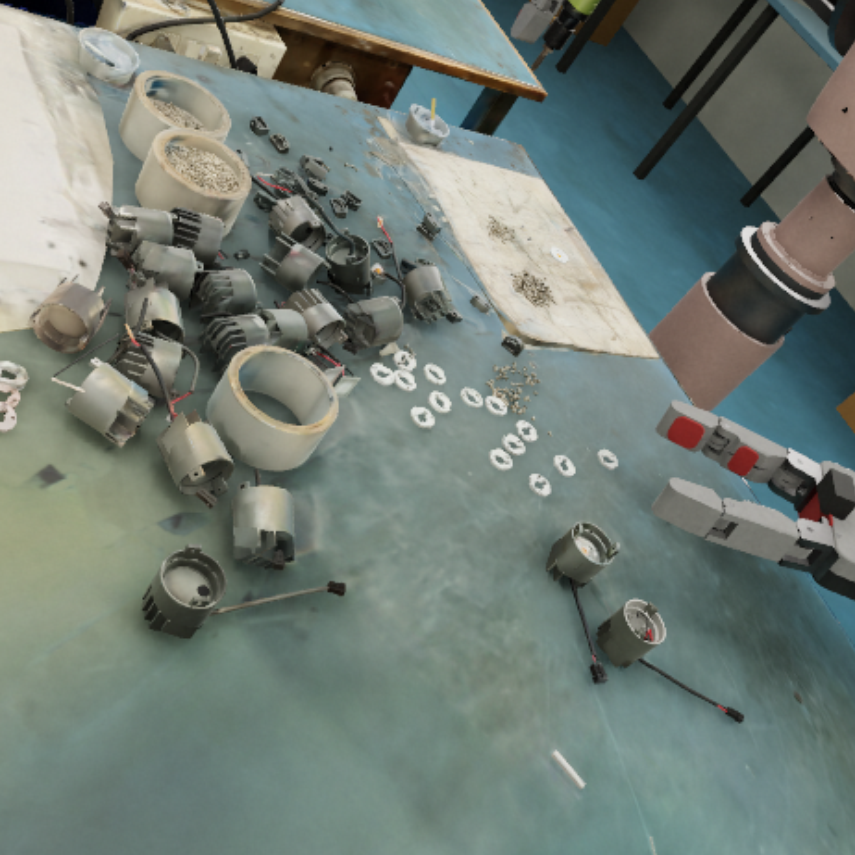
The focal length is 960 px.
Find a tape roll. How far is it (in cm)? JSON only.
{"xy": [173, 185], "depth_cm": 85.7}
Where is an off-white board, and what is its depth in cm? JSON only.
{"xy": [493, 263], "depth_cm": 115.4}
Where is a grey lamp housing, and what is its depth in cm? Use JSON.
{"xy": [426, 291], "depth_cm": 97.6}
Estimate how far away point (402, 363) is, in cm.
93.8
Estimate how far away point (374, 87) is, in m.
1.524
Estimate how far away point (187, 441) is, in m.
0.688
